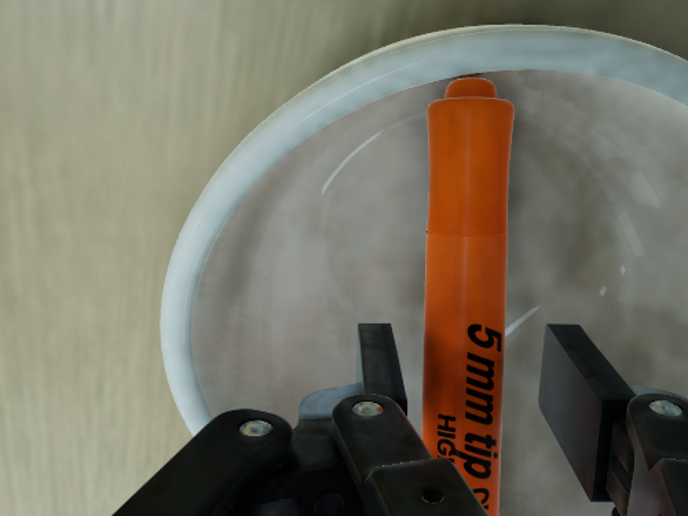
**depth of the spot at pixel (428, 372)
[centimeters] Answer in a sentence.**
The estimated depth of the spot at pixel (428, 372) from the camera is 16.4 centimetres.

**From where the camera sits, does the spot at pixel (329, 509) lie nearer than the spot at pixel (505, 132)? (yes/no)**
Yes.

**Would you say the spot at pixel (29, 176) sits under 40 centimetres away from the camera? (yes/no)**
Yes.

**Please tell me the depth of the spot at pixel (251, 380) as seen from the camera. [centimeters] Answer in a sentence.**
From the viewpoint of this photo, the spot at pixel (251, 380) is 17.9 centimetres away.

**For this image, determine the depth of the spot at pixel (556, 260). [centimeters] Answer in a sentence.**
The estimated depth of the spot at pixel (556, 260) from the camera is 19.9 centimetres.

